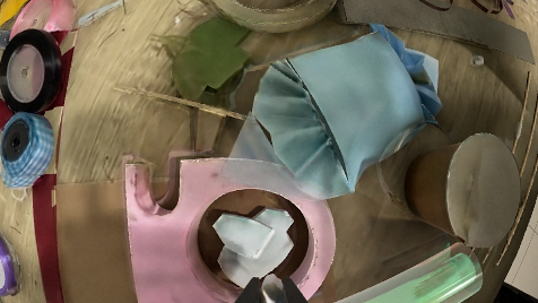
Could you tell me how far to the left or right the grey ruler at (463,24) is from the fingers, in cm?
Roughly 15.8 cm right.
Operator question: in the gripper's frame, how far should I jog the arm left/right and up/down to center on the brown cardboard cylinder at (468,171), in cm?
Go 9.4 cm right and 5.3 cm up.
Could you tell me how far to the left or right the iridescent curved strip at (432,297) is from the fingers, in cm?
Roughly 9.6 cm right.
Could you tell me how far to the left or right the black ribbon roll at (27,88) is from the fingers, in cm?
Roughly 19.1 cm left.
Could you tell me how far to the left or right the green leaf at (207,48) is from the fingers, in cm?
Roughly 4.1 cm left.
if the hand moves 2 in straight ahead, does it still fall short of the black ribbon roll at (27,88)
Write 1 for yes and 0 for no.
1
